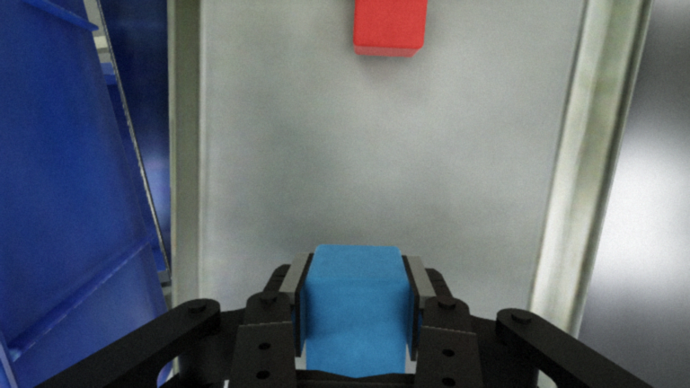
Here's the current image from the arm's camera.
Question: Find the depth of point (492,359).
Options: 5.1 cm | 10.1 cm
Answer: 10.1 cm

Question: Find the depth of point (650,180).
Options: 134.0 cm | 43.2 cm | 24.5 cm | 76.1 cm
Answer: 24.5 cm

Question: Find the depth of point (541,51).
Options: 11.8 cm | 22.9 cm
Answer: 22.9 cm

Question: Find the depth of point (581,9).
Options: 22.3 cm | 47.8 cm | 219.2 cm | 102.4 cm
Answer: 22.3 cm

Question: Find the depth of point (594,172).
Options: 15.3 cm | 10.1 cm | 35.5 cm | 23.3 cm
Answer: 23.3 cm

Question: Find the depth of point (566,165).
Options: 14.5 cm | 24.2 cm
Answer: 24.2 cm

